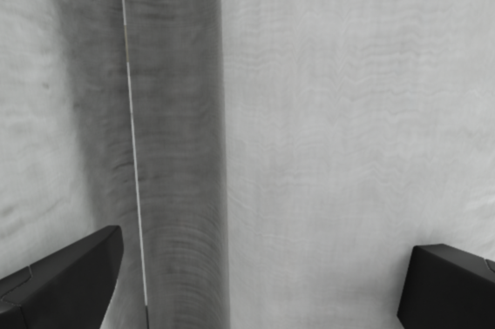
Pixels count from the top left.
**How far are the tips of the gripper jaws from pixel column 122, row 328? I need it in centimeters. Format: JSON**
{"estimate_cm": 12.8}

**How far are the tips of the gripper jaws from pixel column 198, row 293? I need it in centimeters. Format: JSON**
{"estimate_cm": 8.9}

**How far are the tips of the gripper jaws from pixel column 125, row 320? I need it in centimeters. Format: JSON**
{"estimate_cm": 13.1}

